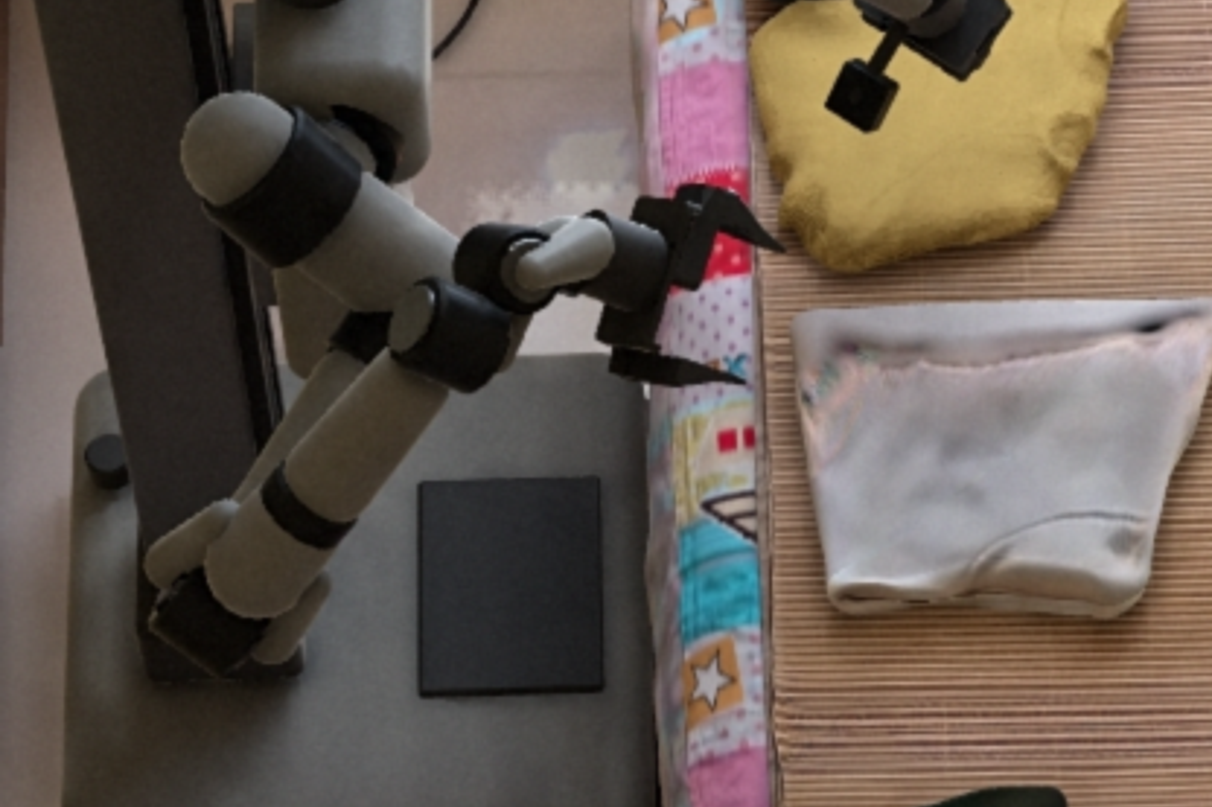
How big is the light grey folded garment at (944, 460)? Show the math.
True span ≈ 27.9 cm
Endpoints: (807, 463), (1179, 456)
Span in pixels = sqrt((1179 - 807)^2 + (463 - 456)^2) = 372 px
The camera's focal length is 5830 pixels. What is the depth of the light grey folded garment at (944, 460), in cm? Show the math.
Depth = focal length * true span / span in pixels = 5830 * 27.9 / 372 = 437.2 cm
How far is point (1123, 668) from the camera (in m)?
4.318
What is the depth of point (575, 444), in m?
4.802
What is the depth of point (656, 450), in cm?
445.3
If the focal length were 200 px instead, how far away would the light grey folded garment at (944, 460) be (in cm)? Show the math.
Depth = focal length * true span / span in pixels = 200 * 27.9 / 372 = 15.0 cm
